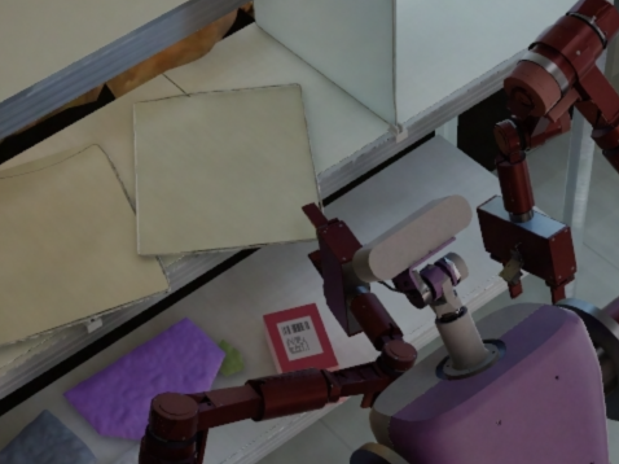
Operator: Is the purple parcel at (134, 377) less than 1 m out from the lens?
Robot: no
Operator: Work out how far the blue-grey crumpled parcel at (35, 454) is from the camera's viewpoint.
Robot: approximately 2.78 m
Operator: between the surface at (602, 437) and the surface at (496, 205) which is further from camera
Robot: the surface at (496, 205)
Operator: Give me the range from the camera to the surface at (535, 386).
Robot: approximately 1.75 m
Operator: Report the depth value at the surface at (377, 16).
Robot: approximately 2.42 m
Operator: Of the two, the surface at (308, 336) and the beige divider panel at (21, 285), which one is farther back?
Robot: the surface at (308, 336)
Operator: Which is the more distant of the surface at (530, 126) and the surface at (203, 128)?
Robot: the surface at (203, 128)
